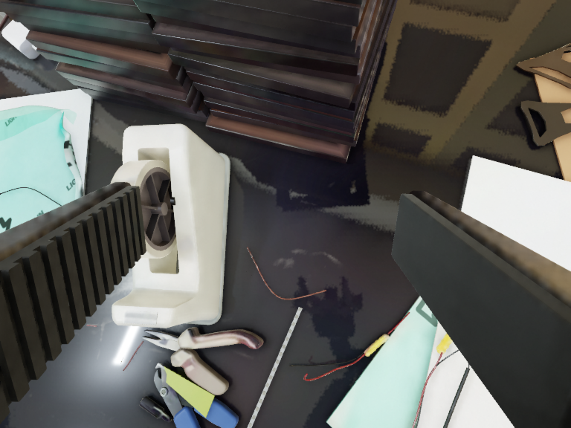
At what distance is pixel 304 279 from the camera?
370 millimetres

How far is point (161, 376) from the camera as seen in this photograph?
35.7cm

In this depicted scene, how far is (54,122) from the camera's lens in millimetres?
455

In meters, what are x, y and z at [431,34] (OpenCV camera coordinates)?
(0.180, -0.222, 0.416)

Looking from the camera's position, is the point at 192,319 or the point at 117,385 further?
the point at 117,385

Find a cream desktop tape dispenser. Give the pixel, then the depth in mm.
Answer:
[172,279], 325 mm

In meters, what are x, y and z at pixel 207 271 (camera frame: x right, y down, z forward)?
(-0.079, 0.058, 0.341)

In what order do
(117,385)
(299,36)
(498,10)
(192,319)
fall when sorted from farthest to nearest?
(498,10)
(117,385)
(192,319)
(299,36)

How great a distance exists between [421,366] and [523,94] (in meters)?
0.322

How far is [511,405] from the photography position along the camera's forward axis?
5.0 centimetres

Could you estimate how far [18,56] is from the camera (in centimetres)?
49.4

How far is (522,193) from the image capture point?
354 millimetres

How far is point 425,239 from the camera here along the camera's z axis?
0.264 ft

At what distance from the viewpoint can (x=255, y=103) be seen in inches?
13.95

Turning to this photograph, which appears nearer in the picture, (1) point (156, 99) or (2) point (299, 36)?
(2) point (299, 36)

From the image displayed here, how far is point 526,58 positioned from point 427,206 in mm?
433

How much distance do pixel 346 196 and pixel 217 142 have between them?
17.3cm

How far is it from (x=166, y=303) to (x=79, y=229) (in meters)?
0.248
